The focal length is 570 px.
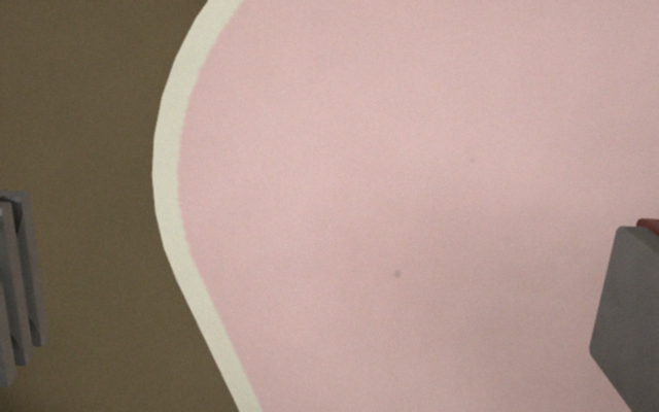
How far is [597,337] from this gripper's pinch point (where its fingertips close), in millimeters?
36

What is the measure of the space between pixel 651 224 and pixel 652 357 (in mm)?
16

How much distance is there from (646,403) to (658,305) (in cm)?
1.1

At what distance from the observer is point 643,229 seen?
0.068m

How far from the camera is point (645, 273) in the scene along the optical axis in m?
0.063

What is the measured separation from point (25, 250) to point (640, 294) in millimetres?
70

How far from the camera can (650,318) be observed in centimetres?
6.1

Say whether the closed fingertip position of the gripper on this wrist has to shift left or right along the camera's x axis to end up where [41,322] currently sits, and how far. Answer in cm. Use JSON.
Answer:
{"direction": "left", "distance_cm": 3.5}

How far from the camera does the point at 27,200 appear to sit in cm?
6.7

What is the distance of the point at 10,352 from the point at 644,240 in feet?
0.238

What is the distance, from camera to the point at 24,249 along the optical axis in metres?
0.068

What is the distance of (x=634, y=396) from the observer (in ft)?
0.209

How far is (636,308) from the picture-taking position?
0.064 m

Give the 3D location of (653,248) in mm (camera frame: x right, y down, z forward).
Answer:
(35, 5, 62)

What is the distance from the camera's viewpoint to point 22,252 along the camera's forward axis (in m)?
0.067

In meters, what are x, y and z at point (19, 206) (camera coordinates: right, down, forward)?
(-0.036, 0.000, 0.066)

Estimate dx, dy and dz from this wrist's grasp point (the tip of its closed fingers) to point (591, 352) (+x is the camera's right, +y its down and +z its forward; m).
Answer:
(0.035, 0.010, 0.002)

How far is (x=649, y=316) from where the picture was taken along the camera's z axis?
62 mm

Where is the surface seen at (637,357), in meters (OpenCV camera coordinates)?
(0.034, 0.017, 0.063)
